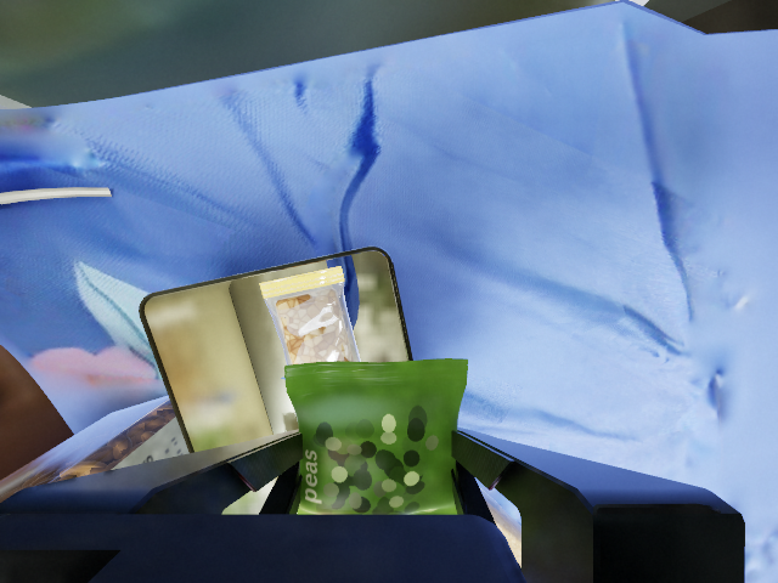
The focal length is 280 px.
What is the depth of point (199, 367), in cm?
16.6
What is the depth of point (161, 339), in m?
0.143
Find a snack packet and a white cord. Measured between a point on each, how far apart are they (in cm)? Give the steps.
Snack packet: pixel (308, 339), depth ≈ 20.2 cm
White cord: pixel (69, 191), depth ≈ 18.7 cm
Gap in the image plane ≈ 18.6 cm
Depth gap = 20.2 − 18.7 = 1.5 cm
Straight-line distance = √(gap in the image plane² + depth gap²) = √(18.6² + 1.5²) = 18.7 cm
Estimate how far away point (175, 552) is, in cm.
3.1
